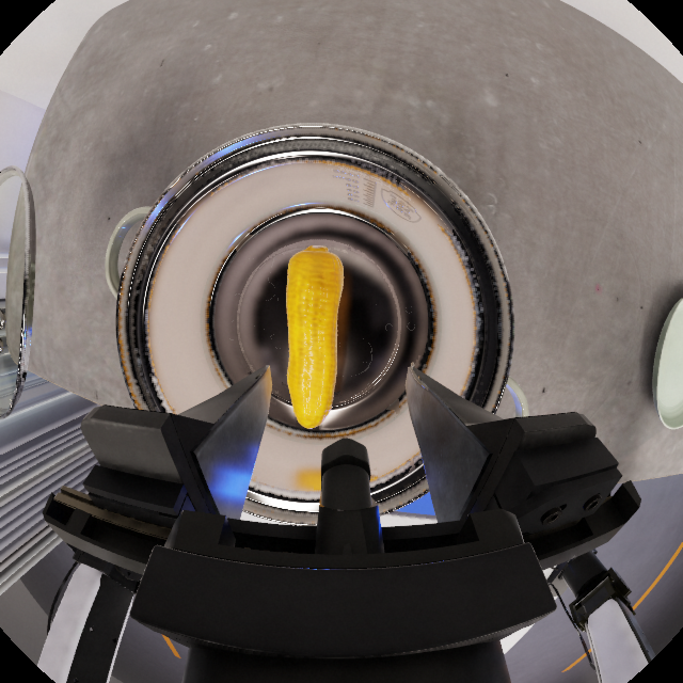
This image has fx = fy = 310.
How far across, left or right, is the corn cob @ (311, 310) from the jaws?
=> 17 millimeters to the left
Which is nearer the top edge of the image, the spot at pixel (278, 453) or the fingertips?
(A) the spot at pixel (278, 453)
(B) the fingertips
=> B
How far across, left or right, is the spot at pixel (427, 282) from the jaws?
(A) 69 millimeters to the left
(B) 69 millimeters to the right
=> B
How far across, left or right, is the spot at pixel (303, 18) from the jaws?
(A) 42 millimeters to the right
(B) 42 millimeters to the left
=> B
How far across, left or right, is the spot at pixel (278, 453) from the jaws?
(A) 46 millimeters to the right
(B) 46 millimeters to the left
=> B
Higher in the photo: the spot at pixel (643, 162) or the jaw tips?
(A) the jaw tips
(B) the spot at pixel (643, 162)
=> B
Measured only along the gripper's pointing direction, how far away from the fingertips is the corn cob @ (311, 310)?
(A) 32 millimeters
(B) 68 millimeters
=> B
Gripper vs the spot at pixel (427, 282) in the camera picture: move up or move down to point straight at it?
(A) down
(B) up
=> B
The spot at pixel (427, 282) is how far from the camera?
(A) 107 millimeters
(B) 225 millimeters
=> B
